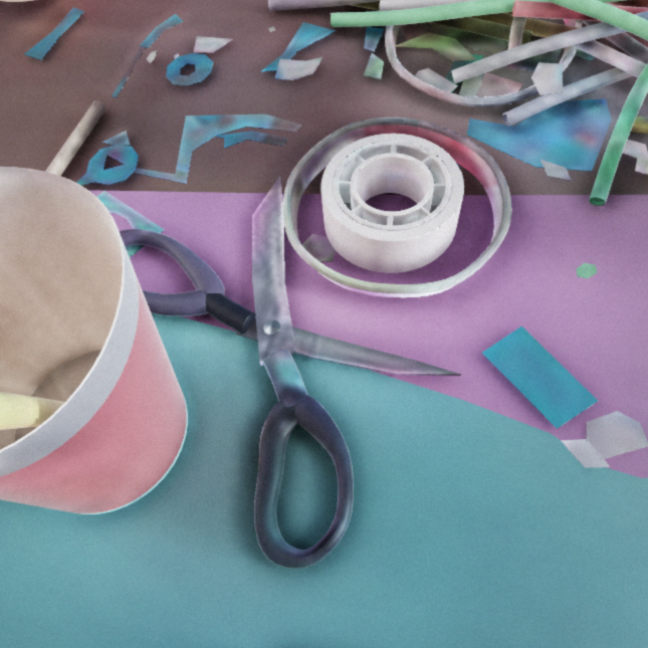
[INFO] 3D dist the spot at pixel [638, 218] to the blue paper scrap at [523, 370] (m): 0.083
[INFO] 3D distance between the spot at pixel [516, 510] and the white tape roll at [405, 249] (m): 0.092
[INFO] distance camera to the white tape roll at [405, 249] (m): 0.201
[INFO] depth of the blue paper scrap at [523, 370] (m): 0.190
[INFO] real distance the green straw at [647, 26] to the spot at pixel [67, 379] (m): 0.260
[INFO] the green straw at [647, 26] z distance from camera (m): 0.230
